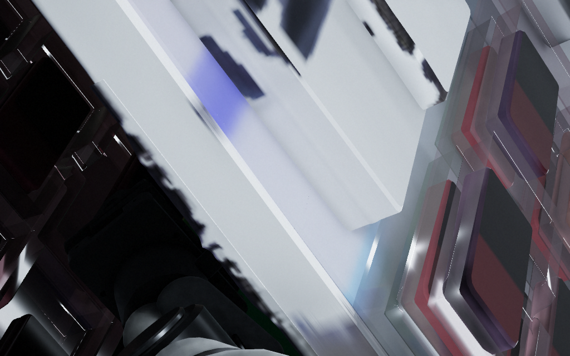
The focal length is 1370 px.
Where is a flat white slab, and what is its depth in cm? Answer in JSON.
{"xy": [352, 109], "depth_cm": 69.1}
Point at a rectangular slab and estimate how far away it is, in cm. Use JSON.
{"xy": [54, 120], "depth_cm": 94.7}
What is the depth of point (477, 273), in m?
0.710
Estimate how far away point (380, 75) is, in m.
0.732
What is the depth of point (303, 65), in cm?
66.5
